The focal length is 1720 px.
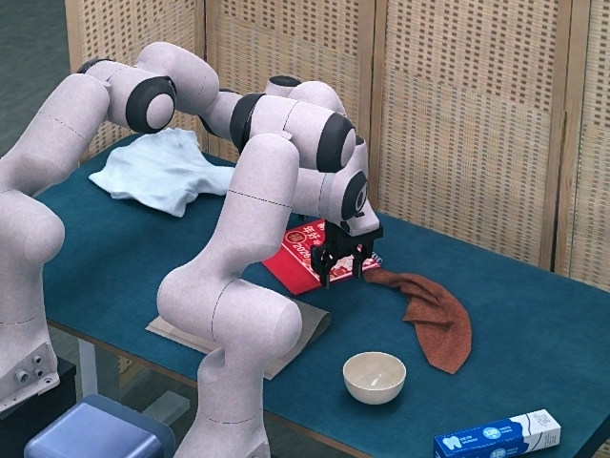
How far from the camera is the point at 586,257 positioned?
12.725 feet

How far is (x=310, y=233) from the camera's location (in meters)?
3.689

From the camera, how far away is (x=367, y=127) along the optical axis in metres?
4.064

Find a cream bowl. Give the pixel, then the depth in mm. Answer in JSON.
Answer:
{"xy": [375, 374], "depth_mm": 3261}

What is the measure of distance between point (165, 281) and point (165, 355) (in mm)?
501

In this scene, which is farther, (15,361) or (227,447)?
(15,361)

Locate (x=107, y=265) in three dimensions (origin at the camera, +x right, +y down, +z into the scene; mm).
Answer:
(-413, 77, 3600)

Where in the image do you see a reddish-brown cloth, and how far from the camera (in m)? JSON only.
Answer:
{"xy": [446, 330], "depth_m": 3.394}

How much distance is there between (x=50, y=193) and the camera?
384.4cm

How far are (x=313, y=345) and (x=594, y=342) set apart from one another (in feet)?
1.811

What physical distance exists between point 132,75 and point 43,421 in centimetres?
67.9

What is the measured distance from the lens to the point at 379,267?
3593 mm

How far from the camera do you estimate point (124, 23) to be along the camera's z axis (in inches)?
155.78

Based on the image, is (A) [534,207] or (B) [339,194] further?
(A) [534,207]

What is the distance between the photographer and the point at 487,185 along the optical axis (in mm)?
3935

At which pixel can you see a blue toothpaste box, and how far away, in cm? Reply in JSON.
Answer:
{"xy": [525, 428], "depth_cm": 307.9}

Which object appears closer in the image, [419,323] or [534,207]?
[419,323]

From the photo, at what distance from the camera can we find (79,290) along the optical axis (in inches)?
138.69

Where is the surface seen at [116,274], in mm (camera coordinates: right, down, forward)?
(-390, 94, 3573)

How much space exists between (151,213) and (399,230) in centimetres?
54.6
